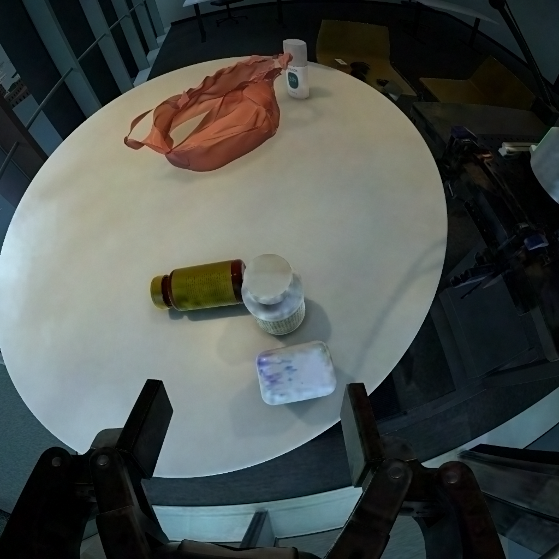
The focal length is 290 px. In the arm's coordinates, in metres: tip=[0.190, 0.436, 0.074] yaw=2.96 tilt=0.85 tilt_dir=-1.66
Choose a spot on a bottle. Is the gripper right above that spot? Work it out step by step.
Bottle: pixel (175, 291)
Where the gripper would land: (276, 389)
Error right in the picture ≈ -0.114 m
Error up in the picture ≈ 0.098 m
Picture right, in the arm's axes = (cos(yaw), sin(yaw)) = (cos(2.96), sin(2.96)) = (-0.984, 0.181)
Picture up, in the arm's axes = (-sin(yaw), cos(yaw)) = (-0.181, -0.984)
Move = error right × picture right + error up × picture up = -0.114 × (-0.984, 0.181) + 0.098 × (-0.181, -0.984) = (0.094, -0.117) m
New position = tip + move = (0.190, 0.436) + (0.094, -0.117) = (0.284, 0.319) m
Length of the move = √(0.094² + (-0.117)²) = 0.150 m
Lined up (within 0.02 m)? 0.150 ≥ 0.02, so no
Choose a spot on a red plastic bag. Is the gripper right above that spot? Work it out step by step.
Red plastic bag: pixel (252, 120)
Where the gripper would land: (276, 389)
Error right in the picture ≈ -0.042 m
Error up in the picture ≈ 0.354 m
Picture right, in the arm's axes = (cos(yaw), sin(yaw)) = (cos(2.96), sin(2.96)) = (-0.984, 0.181)
Picture up, in the arm's axes = (-sin(yaw), cos(yaw)) = (-0.181, -0.984)
Move = error right × picture right + error up × picture up = -0.042 × (-0.984, 0.181) + 0.354 × (-0.181, -0.984) = (-0.023, -0.356) m
New position = tip + move = (0.190, 0.436) + (-0.023, -0.356) = (0.167, 0.080) m
Length of the move = √((-0.023)² + (-0.356)²) = 0.357 m
Lined up (within 0.02 m)? 0.357 ≥ 0.02, so no
